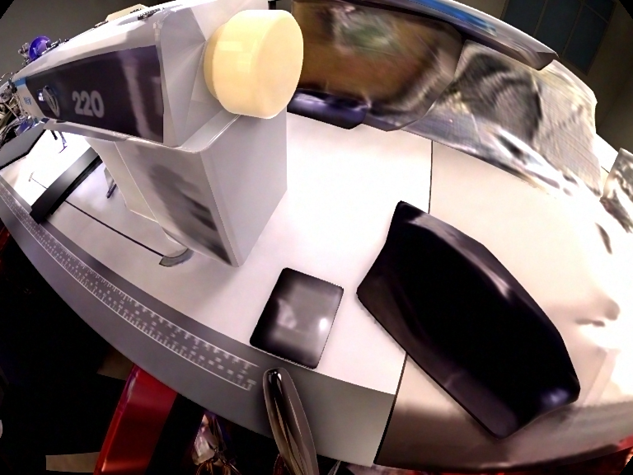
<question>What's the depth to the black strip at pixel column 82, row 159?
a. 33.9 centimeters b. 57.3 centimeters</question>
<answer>a</answer>
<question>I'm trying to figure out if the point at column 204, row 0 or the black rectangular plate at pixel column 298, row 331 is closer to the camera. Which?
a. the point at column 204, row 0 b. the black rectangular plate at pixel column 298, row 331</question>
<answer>a</answer>
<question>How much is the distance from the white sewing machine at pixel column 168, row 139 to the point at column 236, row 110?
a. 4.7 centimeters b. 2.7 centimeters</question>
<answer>a</answer>
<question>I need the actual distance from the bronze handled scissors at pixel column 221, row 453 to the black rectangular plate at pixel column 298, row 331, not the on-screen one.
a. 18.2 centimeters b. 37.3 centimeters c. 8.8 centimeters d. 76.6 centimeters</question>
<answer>b</answer>
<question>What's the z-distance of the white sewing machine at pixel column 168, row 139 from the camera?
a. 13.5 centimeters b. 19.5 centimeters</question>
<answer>a</answer>
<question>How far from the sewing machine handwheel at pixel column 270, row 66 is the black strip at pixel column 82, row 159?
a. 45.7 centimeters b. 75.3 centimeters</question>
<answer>a</answer>
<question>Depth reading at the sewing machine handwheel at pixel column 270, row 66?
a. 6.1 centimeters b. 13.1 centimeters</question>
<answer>b</answer>
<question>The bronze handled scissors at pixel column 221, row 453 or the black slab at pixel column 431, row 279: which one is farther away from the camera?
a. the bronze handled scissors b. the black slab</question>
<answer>a</answer>
